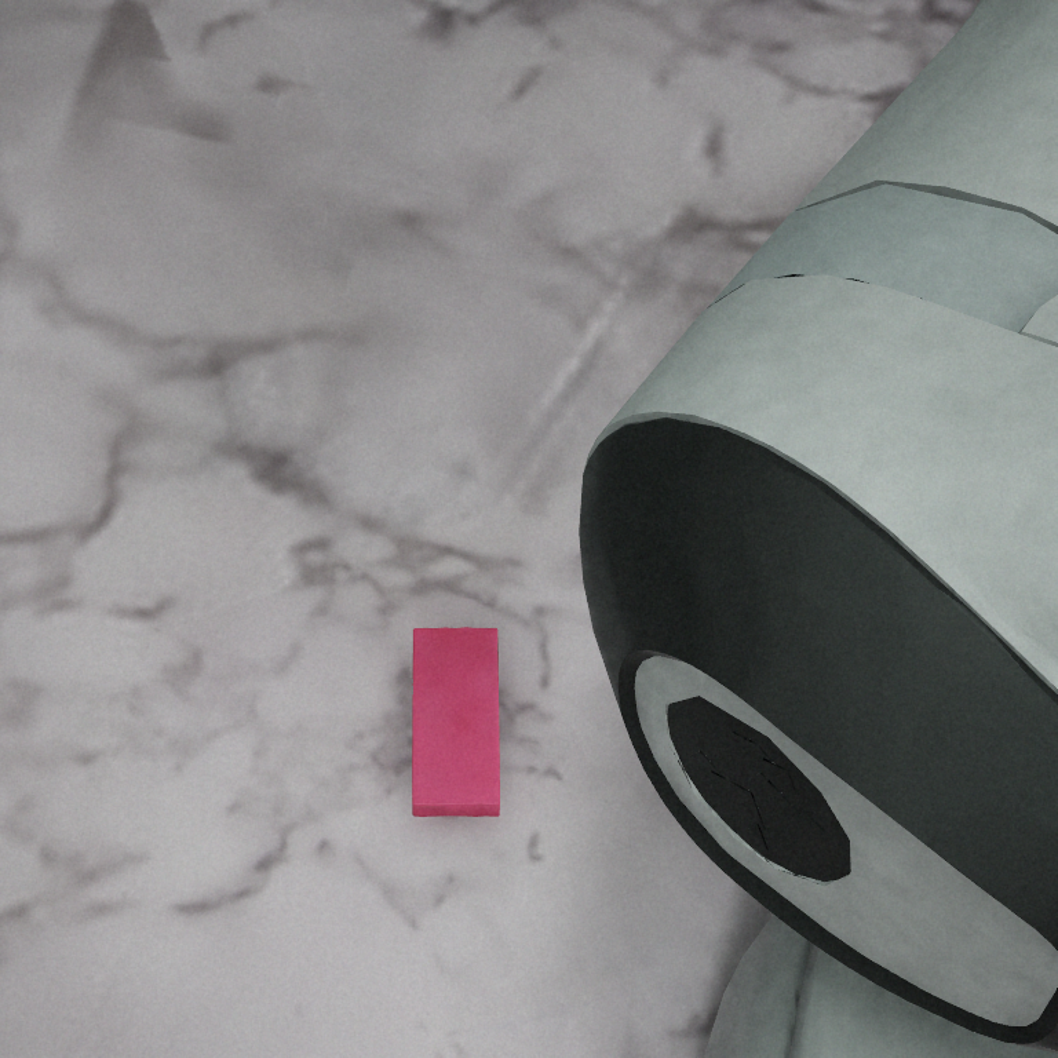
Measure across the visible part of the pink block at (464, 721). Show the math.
Physical span ≈ 1.9 cm
Edge pixels: (412, 721), (498, 721)
Span in pixels = 498 − 412 = 86 px
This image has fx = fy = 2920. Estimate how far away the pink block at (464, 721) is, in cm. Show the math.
Distance = focal length × physical span ÷ span in pixels = 2920 × 1.9 ÷ 86 = 64.5 cm
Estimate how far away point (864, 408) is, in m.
0.36
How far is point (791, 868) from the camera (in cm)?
39.5
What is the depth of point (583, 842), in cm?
62.6
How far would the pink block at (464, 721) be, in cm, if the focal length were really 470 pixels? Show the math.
Distance = focal length × physical span ÷ span in pixels = 470 × 1.9 ÷ 86 = 10.4 cm
